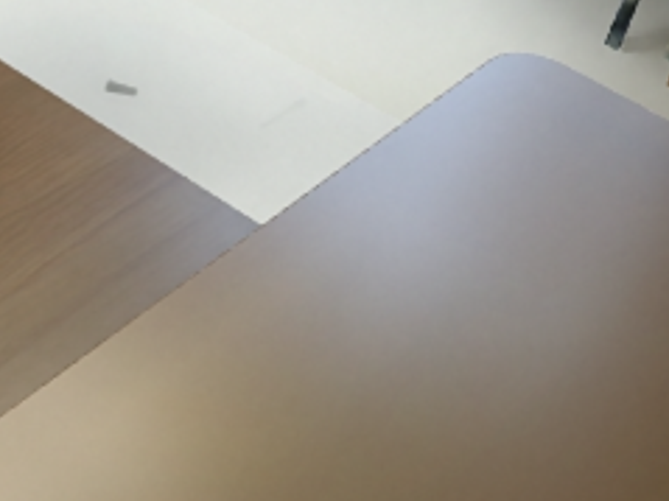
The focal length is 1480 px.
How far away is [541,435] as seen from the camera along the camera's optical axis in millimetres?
356

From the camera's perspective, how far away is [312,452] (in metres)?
0.335

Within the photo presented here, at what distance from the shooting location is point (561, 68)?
477mm

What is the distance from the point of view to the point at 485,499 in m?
0.337

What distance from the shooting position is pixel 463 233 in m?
0.405

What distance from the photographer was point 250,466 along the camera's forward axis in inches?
12.90

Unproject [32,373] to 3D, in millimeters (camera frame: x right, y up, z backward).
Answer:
(-105, -43, -505)

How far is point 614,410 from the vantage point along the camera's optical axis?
1.206ft

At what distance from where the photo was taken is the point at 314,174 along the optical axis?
1.769 meters

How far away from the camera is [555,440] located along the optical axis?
35.5 cm
